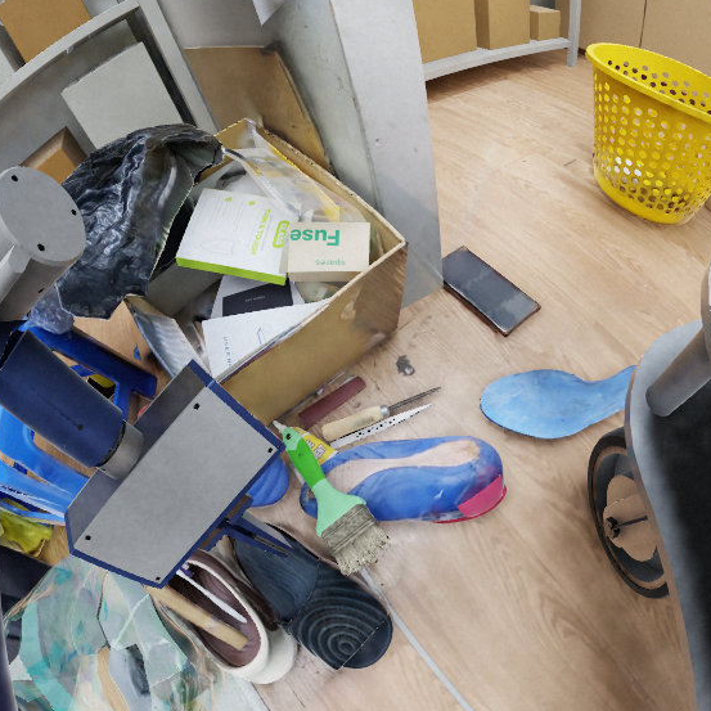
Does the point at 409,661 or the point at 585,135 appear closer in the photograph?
the point at 409,661

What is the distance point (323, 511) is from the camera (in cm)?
39.7

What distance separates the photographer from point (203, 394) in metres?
0.22

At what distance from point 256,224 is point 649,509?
430mm

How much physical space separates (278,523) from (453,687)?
295 mm

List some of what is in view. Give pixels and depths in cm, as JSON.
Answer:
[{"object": "blue insole", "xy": [531, 406], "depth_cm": 44.5}, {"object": "green handled brush", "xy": [349, 517], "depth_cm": 38.0}, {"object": "yellow plastic basket", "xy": [666, 185], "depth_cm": 47.8}]

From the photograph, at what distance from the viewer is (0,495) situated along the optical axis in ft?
1.40

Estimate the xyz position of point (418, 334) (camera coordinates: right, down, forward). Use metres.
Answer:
(0.090, -0.030, 0.550)

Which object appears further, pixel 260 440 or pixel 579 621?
pixel 579 621

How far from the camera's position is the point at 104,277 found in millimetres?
306

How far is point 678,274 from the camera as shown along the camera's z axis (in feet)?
1.69

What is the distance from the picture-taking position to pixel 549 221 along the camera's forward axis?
620 mm

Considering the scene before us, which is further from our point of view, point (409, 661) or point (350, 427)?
point (350, 427)

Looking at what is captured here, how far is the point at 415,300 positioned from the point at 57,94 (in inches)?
41.84

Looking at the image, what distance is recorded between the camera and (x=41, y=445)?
0.59 meters

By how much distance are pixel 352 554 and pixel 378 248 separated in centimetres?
33.1

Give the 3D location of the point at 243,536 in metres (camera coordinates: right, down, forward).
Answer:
(-0.091, 0.146, 0.281)

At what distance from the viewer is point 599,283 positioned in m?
0.54
